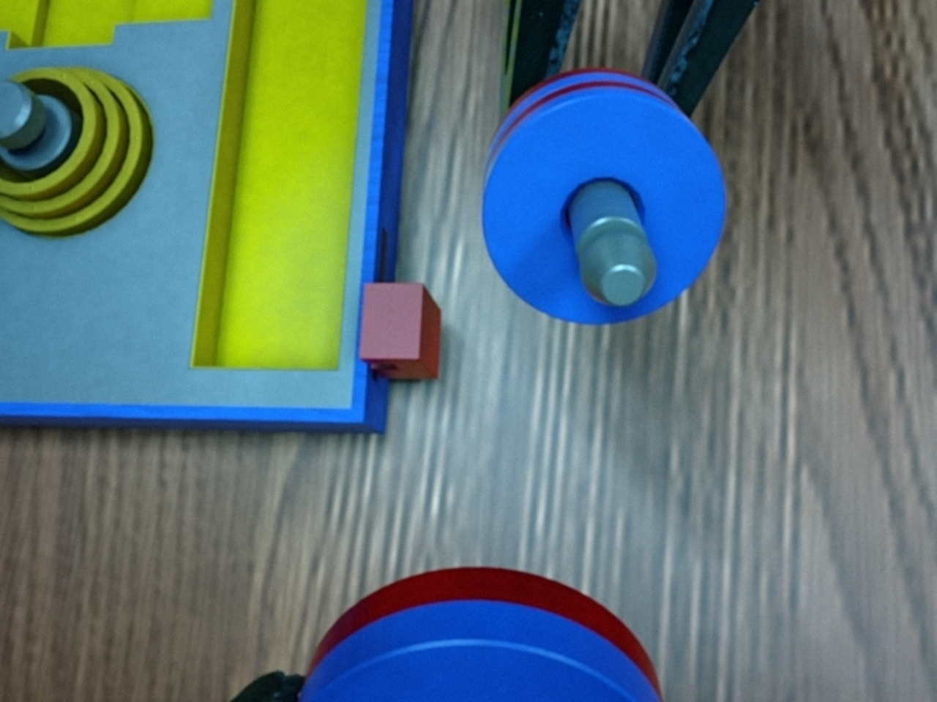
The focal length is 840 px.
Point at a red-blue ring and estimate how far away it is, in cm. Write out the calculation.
Pixel: (672, 194)
Endpoints: (603, 80), (603, 324)
Span in pixels = 324 - 80 = 244 px
Actual span: about 3.9 cm
Distance = focal length * actual span / span in pixels = 840 * 3.9 / 244 = 13.4 cm
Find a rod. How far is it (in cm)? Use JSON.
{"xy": [616, 265], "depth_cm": 10.7}
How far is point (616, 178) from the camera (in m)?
0.129
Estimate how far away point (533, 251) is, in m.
0.136
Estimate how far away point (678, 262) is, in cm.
13.5
